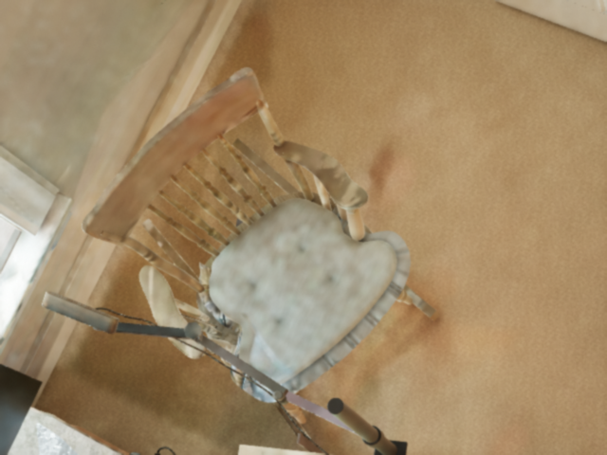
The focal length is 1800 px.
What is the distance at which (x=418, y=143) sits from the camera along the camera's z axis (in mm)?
4889

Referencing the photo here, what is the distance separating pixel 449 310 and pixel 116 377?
933mm

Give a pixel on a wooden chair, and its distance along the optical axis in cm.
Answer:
[175,155], 414.7 cm

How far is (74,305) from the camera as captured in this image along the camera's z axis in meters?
3.807

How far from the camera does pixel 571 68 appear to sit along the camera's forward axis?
4837mm

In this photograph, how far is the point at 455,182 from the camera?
4835mm

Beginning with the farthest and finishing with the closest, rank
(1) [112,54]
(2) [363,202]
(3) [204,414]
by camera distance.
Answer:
(3) [204,414] → (1) [112,54] → (2) [363,202]

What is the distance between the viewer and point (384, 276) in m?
4.317

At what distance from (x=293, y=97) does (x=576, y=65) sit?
0.782 meters

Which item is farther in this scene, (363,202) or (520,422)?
(520,422)

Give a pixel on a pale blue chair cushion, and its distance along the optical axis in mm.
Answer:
(303, 298), 4350 mm

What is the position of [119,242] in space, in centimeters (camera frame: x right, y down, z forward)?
(-42.5, 3.4, 415.7)

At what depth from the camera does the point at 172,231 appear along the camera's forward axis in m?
4.999

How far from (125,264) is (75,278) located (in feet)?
0.596

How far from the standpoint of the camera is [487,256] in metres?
4.763

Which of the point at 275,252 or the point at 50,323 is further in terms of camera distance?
the point at 50,323

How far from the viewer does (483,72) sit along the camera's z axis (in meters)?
4.895

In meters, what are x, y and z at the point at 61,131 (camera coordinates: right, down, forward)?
(-0.596, -0.237, 4.437)

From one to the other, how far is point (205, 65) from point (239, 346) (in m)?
1.018
